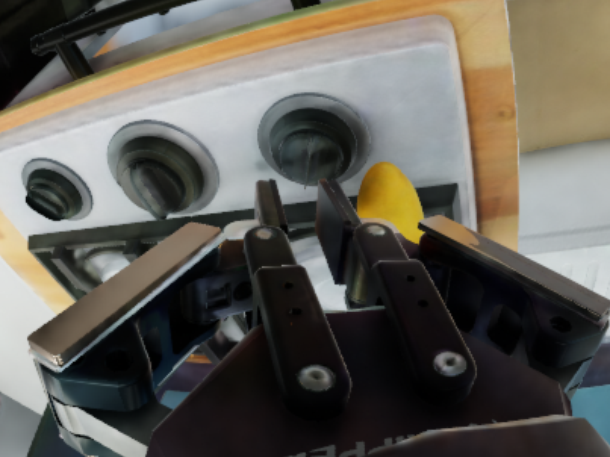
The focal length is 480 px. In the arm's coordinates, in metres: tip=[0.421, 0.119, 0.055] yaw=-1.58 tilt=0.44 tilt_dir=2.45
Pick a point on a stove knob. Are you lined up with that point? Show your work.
Stove knob: at (303, 135)
Spot straight below the gripper: (306, 154)
Error right in the picture: about -0.002 m
Error up in the picture: about 0.008 m
Picture right, in the arm's axes = (cos(yaw), sin(yaw)) = (cos(-1.58), sin(-1.58)) = (-0.009, -1.000)
Picture up, in the arm's axes = (-sin(yaw), cos(yaw)) = (1.000, -0.009)
Move = error right * picture right + error up * picture up = -0.002 * (-0.009, -1.000) + 0.008 * (1.000, -0.009) = (0.008, 0.002) m
Goal = tip + move = (0.421, 0.119) + (0.008, 0.002) = (0.429, 0.121) m
Length of the move = sqrt(0.008^2 + 0.002^2) = 0.008 m
Lined up (within 0.02 m)? 0.008 < 0.02, so yes
